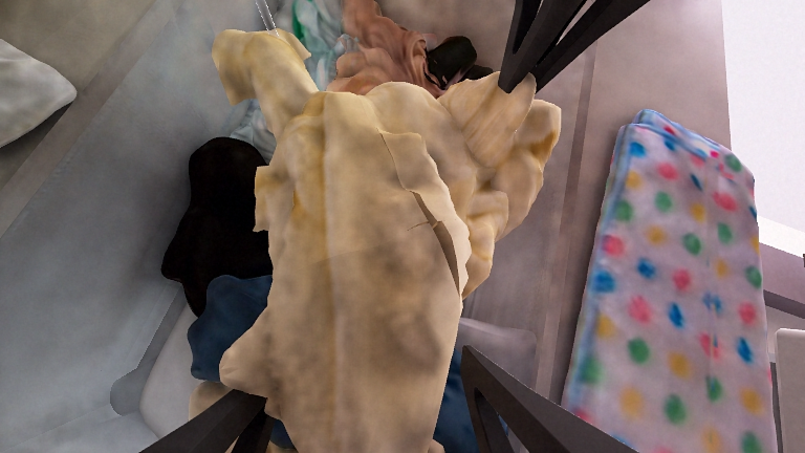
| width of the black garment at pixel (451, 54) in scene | 6.1 centimetres. |
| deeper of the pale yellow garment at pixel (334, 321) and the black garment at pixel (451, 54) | The black garment. |
